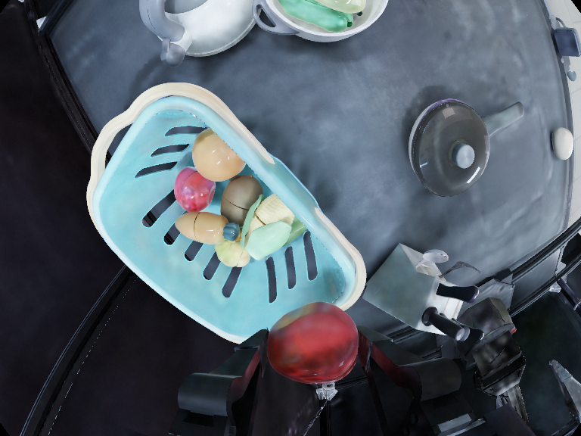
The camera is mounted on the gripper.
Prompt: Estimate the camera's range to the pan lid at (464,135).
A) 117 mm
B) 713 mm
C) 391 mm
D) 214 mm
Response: D

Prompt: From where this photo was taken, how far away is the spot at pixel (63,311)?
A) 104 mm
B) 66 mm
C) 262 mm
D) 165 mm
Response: D

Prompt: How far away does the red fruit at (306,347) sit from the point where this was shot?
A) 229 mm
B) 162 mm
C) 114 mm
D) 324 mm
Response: C

